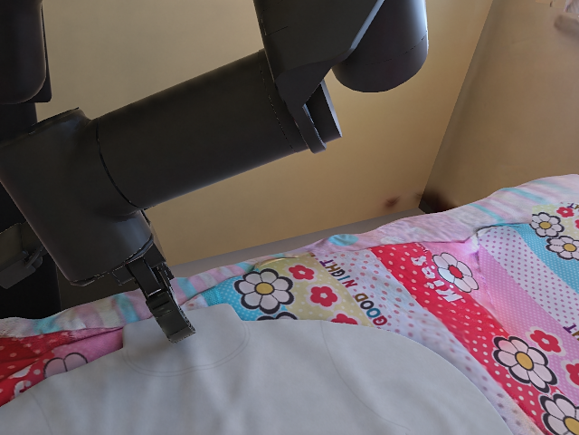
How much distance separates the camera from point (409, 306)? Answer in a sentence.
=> Along the camera's viewing axis, point (409, 306) is 0.76 m out.
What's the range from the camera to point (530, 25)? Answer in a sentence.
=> In this image, the depth of point (530, 25) is roughly 1.55 m.
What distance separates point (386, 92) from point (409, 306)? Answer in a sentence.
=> A straight line from point (386, 92) to point (409, 306) would be 1.02 m long.
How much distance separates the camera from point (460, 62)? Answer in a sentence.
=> The camera is separated from point (460, 62) by 1.72 m.
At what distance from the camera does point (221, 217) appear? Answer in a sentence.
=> Measured from the camera, point (221, 217) is 1.57 m away.
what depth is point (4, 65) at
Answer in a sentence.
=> From where the picture was taken, point (4, 65) is about 0.52 m away.
